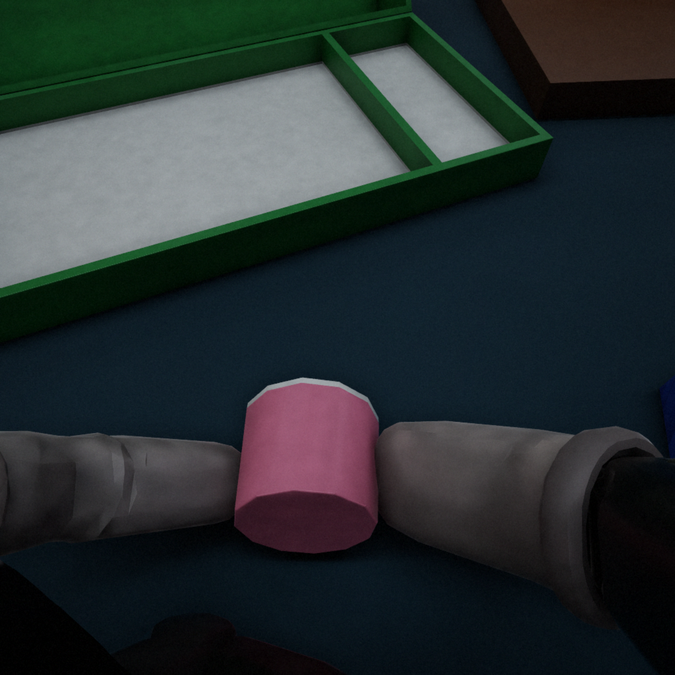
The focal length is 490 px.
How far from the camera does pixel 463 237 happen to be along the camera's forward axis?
0.485 ft

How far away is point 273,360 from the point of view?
0.123m

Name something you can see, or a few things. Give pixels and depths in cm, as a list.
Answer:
- pink cylinder [282,492]: 7.5 cm

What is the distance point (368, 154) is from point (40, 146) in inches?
4.37

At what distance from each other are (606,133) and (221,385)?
6.44 inches

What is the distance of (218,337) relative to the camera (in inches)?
5.01

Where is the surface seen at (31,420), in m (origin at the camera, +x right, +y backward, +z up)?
(-0.072, -0.114, -0.020)

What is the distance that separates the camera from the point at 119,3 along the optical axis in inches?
7.25

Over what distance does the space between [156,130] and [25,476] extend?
144mm

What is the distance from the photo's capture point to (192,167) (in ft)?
0.522

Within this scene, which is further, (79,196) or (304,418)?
(79,196)

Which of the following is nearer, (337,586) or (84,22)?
(337,586)

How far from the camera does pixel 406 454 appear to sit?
0.265 ft

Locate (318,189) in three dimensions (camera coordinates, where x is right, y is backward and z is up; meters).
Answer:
(-0.006, -0.153, 0.046)

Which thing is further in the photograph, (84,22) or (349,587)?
(84,22)

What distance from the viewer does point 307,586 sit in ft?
0.311

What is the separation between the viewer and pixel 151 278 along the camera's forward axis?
0.129 m

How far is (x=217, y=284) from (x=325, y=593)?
84 millimetres
